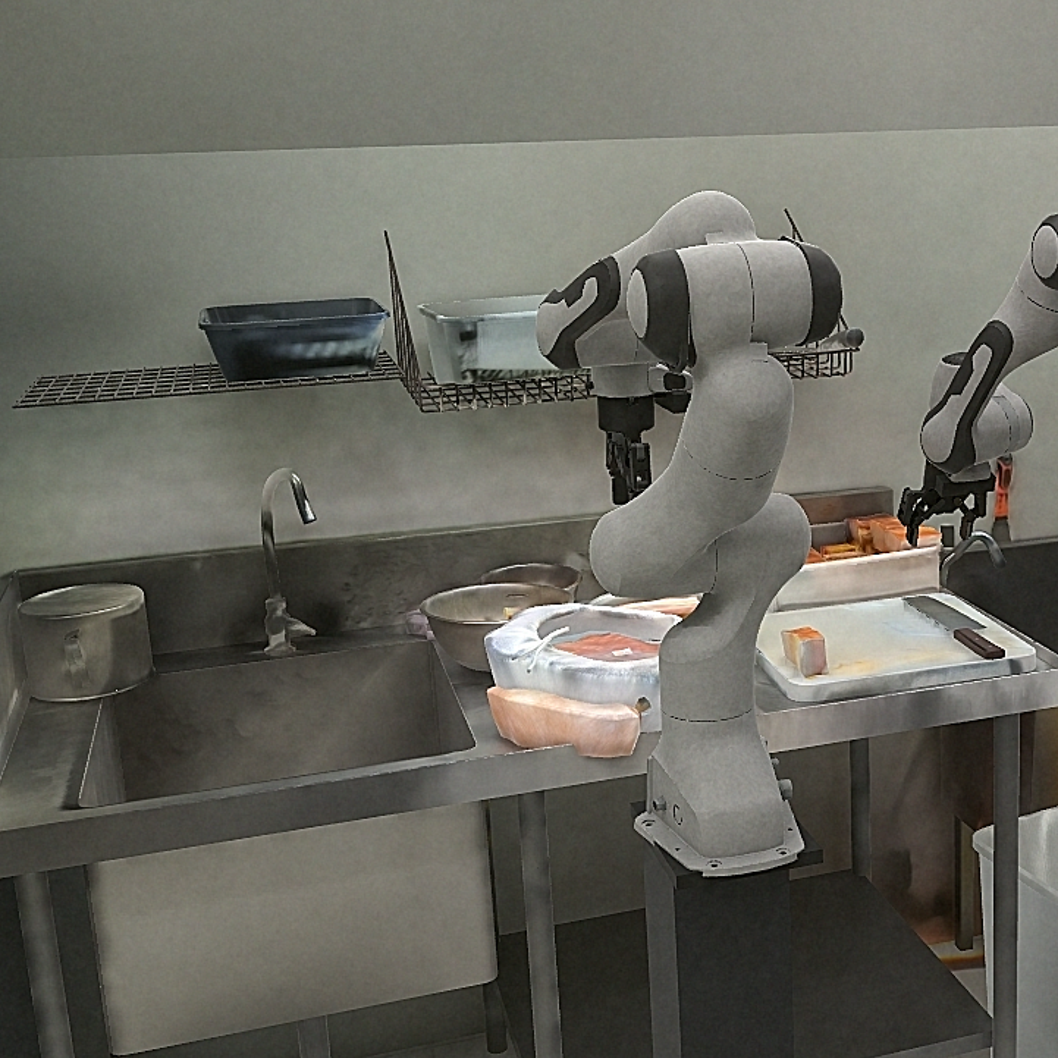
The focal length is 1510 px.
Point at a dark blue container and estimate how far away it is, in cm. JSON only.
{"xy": [232, 333], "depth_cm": 215.4}
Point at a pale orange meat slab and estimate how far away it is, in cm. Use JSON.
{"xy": [615, 725], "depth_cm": 199.4}
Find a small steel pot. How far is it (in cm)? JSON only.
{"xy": [65, 624], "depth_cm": 224.5}
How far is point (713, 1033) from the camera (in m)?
1.778
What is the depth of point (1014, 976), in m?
2.384
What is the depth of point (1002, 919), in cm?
235.8
